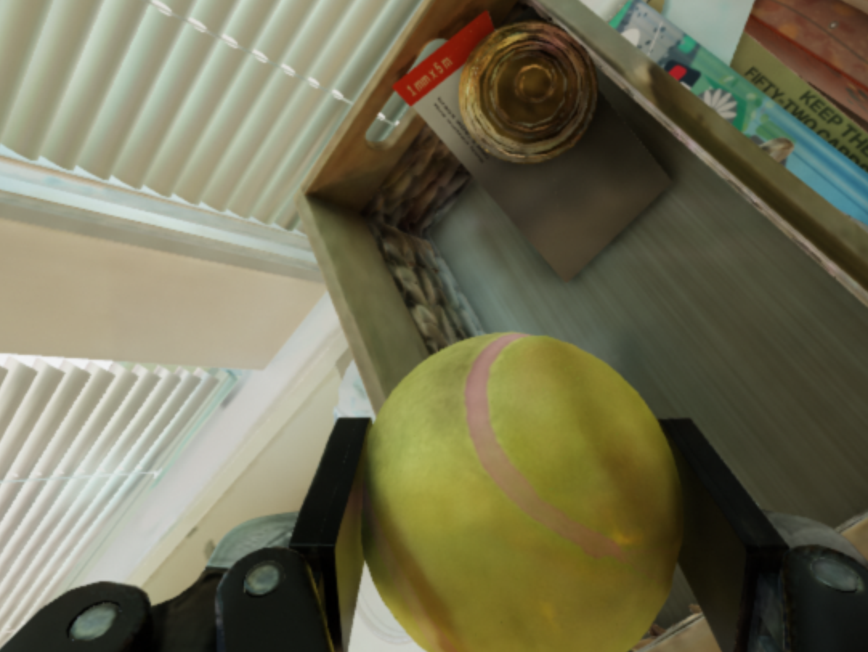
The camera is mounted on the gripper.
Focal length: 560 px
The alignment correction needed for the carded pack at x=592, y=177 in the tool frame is 0.064m to the right and 0.039m up.
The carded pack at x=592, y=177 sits 0.310m from the camera.
